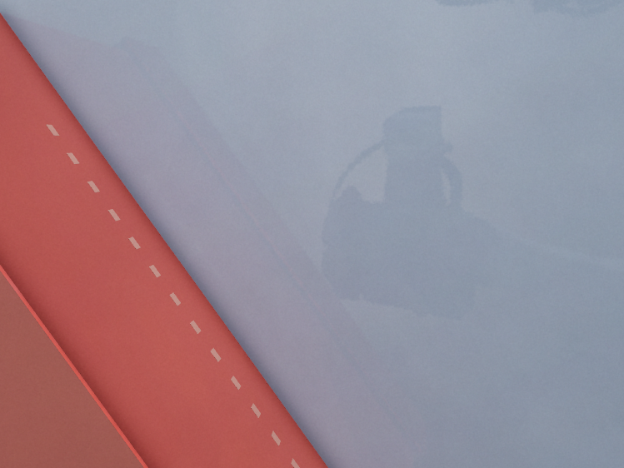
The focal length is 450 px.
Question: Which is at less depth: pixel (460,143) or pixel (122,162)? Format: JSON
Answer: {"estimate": "pixel (460,143)"}

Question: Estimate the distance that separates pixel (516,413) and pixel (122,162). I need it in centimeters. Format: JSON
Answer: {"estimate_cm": 18.2}

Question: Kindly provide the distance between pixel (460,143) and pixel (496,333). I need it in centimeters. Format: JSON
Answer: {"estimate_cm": 6.9}

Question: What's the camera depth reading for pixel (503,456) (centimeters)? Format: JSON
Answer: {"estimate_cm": 17.5}

